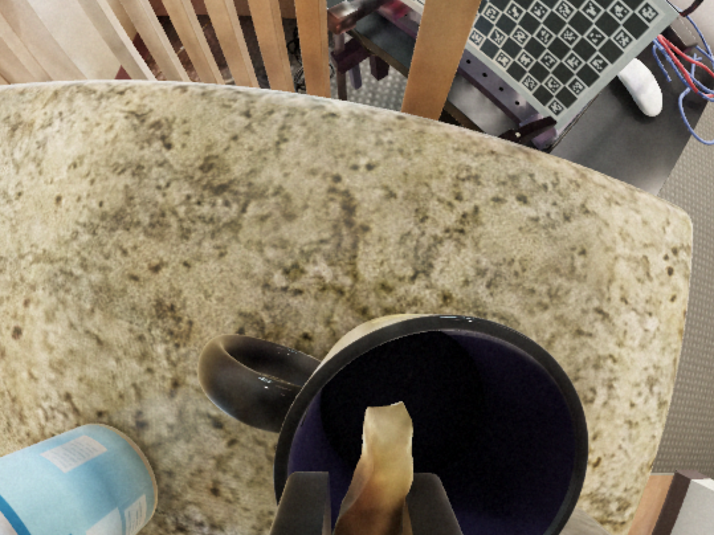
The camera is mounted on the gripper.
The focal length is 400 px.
### Which is the closer of the two, the point at <543, 503> or the point at <673, 416>? Answer in a sentence.
The nearer one is the point at <543, 503>.

### Can you tell me whether the point at <115, 355> or the white handheld controller at <639, 73> is closer to the camera? Tell me briefly.
Closer: the point at <115, 355>

### How far away does the point at <5, 57> sit from the point where this was shot? Report lengths in cm. Round it. Answer in a sentence.
The point at <5, 57> sits about 32cm away.

### The white handheld controller at <639, 73> is how far from the point at <543, 503>? Report lengths in cm. Round it. Answer in a sentence.
My estimate is 57cm.

